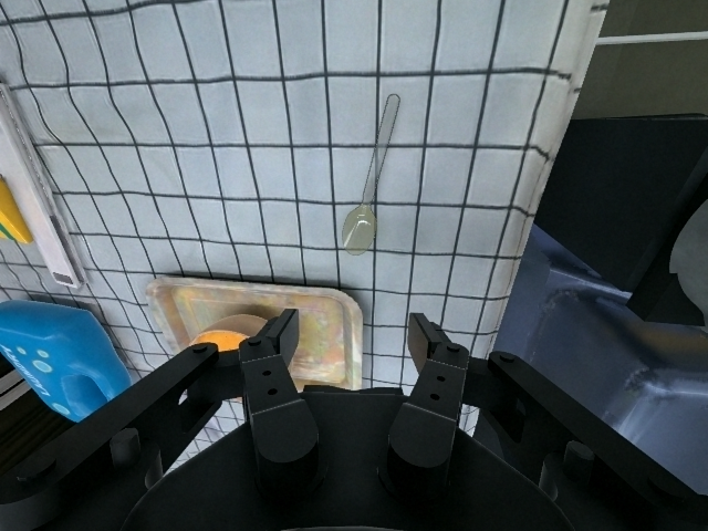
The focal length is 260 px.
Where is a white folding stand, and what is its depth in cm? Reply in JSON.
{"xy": [48, 226], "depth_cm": 28.9}
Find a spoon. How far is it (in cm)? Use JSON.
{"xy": [366, 222], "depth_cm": 24.7}
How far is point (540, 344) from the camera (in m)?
0.446
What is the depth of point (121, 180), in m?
0.267
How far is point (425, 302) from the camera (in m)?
0.283
